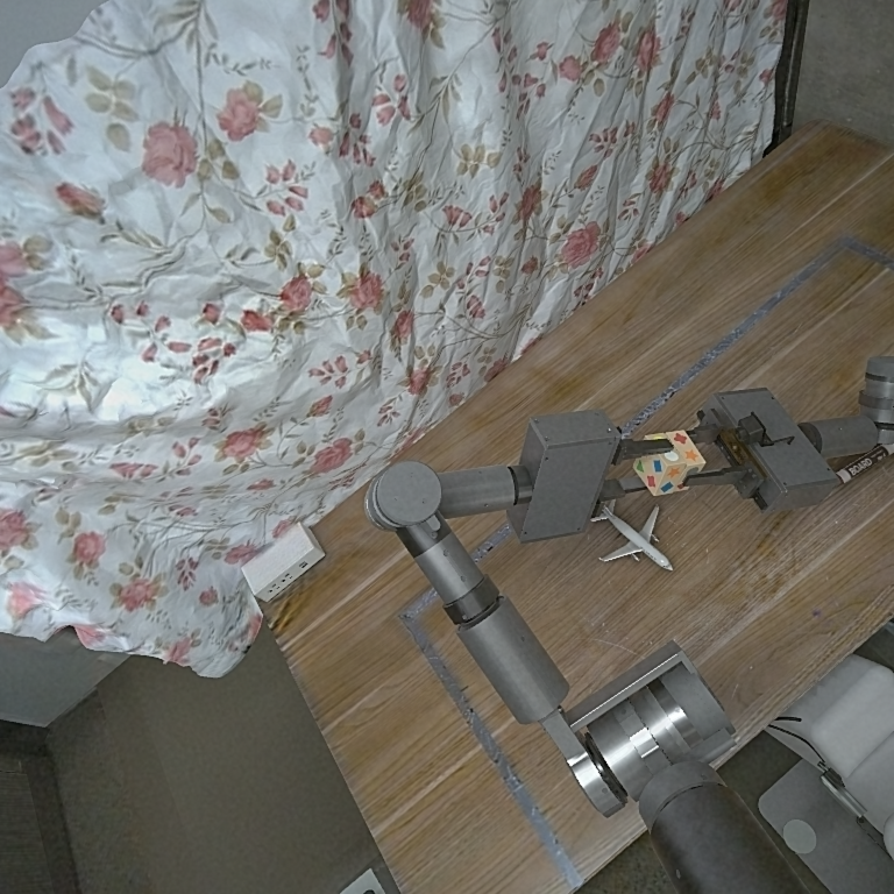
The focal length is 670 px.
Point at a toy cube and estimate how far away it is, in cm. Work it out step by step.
Location: (654, 467)
Edges: (641, 479), (693, 444)
Apparent size = sqrt((693 - 641)^2 + (479 - 444)^2) = 63 px
Real size: about 6.9 cm
Distance from the camera = focal length * real size / apparent size = 670 * 6.9 / 63 = 73.4 cm
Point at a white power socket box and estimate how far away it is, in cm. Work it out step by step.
Location: (281, 553)
Edges: (250, 588), (314, 536)
Apparent size = sqrt((314 - 250)^2 + (588 - 536)^2) = 82 px
Real size: about 14.6 cm
Distance from the camera = focal length * real size / apparent size = 670 * 14.6 / 82 = 119.3 cm
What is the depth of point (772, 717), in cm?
89.8
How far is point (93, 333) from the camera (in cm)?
76.8
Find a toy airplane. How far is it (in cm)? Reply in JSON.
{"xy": [631, 548], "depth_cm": 105.6}
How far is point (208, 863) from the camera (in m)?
1.920
